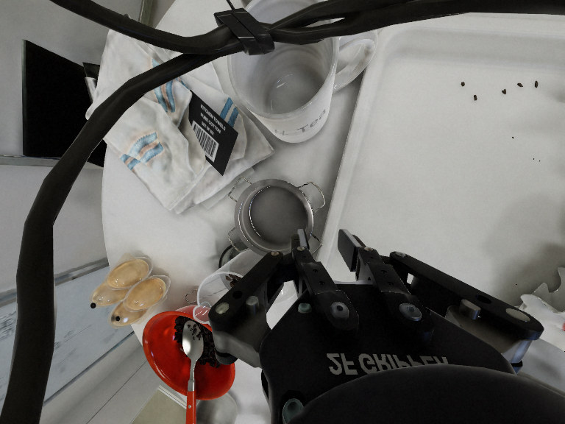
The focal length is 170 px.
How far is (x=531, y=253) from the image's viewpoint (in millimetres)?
187

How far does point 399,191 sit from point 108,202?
46.3 centimetres

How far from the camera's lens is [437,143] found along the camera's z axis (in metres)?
0.185

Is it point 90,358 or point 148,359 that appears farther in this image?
point 90,358

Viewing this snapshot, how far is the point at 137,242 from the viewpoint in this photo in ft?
1.011

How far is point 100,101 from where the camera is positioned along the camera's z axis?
0.189 meters

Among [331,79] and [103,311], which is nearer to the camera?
[331,79]

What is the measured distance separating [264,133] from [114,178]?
0.909ft

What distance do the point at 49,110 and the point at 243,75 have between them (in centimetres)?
46.6

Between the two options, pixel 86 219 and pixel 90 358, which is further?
pixel 90 358

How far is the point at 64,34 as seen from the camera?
1.032 ft

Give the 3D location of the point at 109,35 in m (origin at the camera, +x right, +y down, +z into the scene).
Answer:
(-0.176, -0.179, 0.172)

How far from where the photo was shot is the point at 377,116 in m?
0.191

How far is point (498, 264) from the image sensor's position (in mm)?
196

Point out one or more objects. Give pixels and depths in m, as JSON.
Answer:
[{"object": "white folded cloths", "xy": [137, 137], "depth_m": 0.196}, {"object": "spoon", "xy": [196, 352], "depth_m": 0.293}, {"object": "red bowl", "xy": [165, 355], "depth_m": 0.297}, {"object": "metal pot", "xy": [270, 213], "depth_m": 0.232}]

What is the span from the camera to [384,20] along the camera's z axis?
0.227 feet

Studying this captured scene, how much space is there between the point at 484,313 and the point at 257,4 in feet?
0.723

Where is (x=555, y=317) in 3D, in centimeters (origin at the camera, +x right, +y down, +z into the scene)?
(29.5, 11.4, 18.2)
